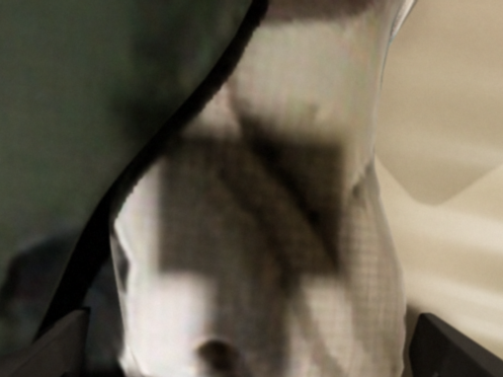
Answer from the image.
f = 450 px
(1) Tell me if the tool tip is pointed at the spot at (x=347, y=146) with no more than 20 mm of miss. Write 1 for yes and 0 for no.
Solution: 0
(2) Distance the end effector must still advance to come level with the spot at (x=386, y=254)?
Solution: 11 mm
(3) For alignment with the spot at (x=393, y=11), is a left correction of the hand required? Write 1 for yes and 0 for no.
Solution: 0
